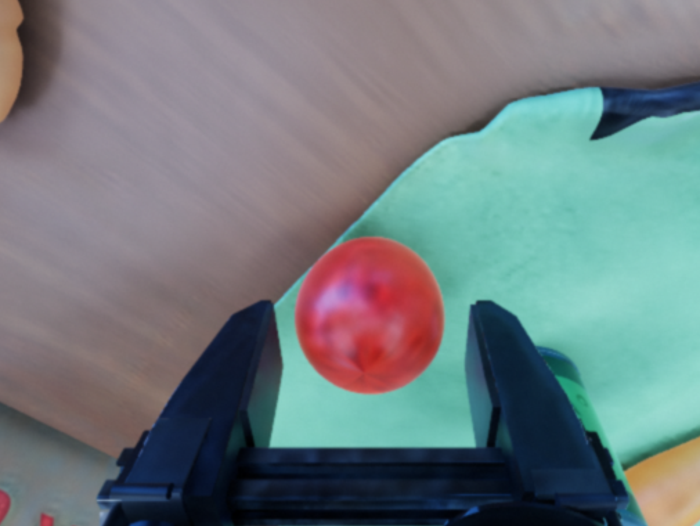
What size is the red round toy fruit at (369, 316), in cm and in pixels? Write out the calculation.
Actual size ≈ 4.2 cm
Edges: (316, 370), (424, 262)
Apparent size = √((424 − 316)² + (370 − 262)²) = 153 px
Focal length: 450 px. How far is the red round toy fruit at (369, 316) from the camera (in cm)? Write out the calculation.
Depth = focal length × actual size / apparent size = 450 × 4.2 / 153 = 12.4 cm
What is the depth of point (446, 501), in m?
0.08
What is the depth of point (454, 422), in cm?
19.3
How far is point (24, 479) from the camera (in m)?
0.19
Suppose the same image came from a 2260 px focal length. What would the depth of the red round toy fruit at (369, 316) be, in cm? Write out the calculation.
Depth = focal length × actual size / apparent size = 2260 × 4.2 / 153 = 62.0 cm
